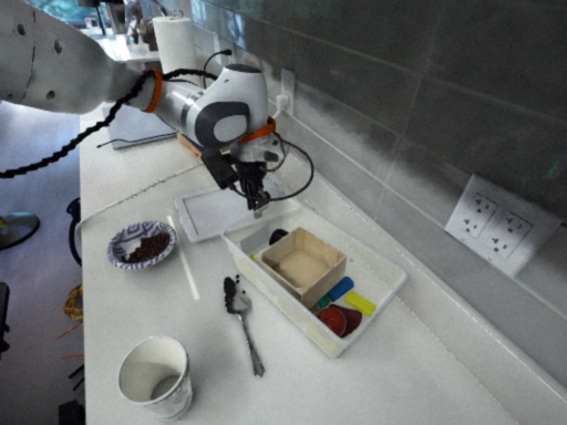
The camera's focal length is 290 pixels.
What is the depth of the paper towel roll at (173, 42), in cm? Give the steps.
True size ≈ 17.4 cm
Endpoints: (157, 45), (193, 40)
Size in the image = sqrt((193 - 157)^2 + (45 - 40)^2) = 36 px
Distance = focal length * true size / size in the image = 290 * 17.4 / 36 = 140.2 cm
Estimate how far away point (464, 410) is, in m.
0.47
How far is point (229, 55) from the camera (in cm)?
111.6
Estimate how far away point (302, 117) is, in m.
0.79
